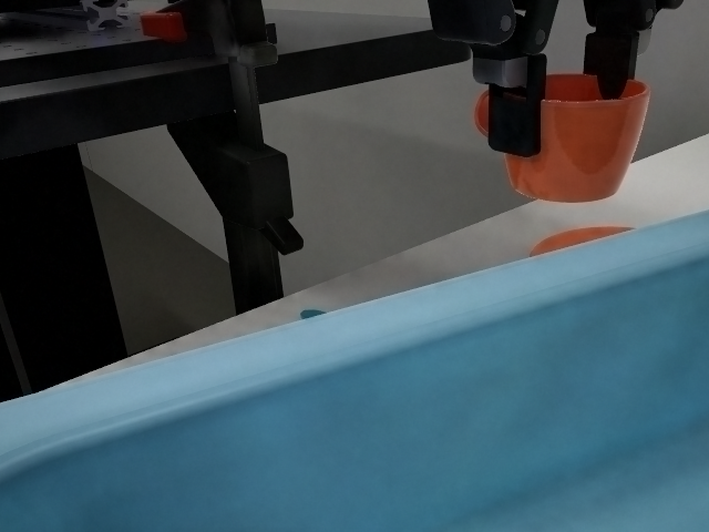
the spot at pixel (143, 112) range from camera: 13.7in
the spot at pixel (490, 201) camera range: 40.6in
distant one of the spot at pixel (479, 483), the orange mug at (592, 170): The orange mug at (592, 170)
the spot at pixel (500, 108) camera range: 10.1in
